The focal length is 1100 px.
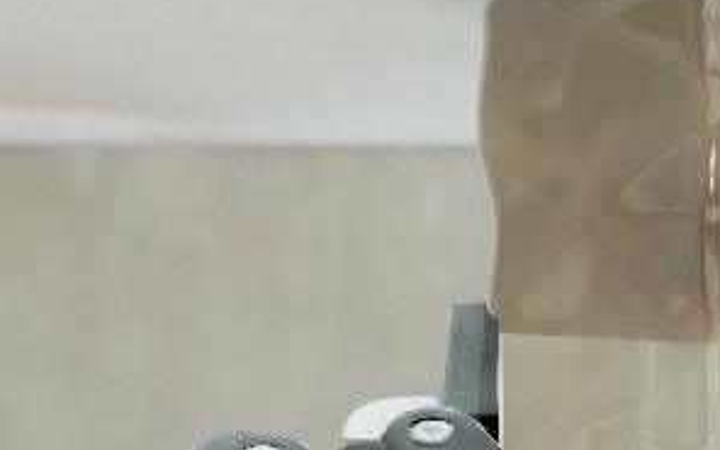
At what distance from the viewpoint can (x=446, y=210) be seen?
1.240 feet

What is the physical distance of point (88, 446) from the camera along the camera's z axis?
1.279 ft

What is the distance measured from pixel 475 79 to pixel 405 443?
0.146m

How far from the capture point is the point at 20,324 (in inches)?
15.56

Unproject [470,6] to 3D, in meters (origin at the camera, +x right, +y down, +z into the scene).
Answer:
(0.019, -0.037, 0.187)

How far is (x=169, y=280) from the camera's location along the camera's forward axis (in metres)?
0.389

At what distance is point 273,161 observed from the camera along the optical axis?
0.387 meters

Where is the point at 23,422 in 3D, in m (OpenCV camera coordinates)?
(-0.113, 0.067, 0.393)

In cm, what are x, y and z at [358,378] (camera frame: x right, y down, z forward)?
(0.0, 5.2, 37.9)

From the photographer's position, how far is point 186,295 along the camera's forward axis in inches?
15.29

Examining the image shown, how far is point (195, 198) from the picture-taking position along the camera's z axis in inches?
15.34

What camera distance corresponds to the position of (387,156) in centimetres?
38.2

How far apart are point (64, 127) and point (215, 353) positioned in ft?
0.300

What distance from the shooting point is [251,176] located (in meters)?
0.387
